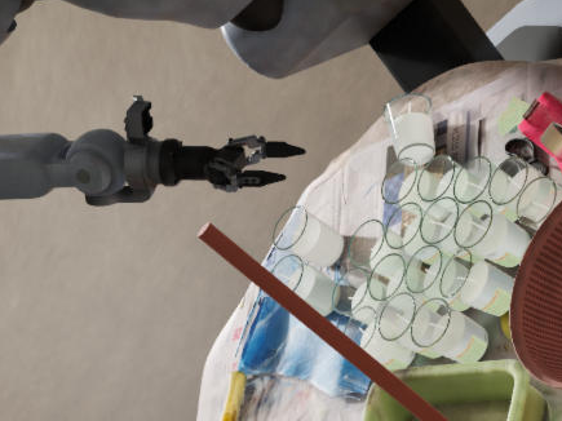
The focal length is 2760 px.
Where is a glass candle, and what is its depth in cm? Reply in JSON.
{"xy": [301, 229], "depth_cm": 394.4}
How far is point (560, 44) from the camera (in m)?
4.432
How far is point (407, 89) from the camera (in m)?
4.377
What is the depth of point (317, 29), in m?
4.048
